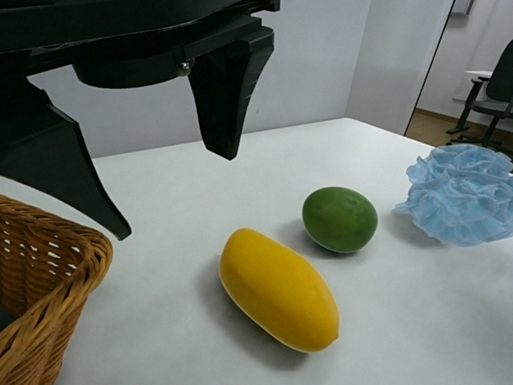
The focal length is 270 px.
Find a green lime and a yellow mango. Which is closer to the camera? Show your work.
Green lime: at (355, 227), depth ≈ 26.9 cm
Yellow mango: at (312, 327), depth ≈ 17.3 cm
Comparison: 17.3 < 26.9
Closer to the camera: yellow mango
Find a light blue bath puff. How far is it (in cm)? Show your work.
Position in the image: (448, 202)
Edges: (452, 243), (487, 148)
Apparent size = sqrt((487 - 452)^2 + (243 - 148)^2) = 101 px
Real size ≈ 11.1 cm
Depth = focal length * real size / apparent size = 270 * 11.1 / 101 = 29.7 cm
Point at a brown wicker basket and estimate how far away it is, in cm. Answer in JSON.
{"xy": [20, 351], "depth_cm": 10.6}
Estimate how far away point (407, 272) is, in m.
0.279
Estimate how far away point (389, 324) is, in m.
0.226
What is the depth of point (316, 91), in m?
0.678
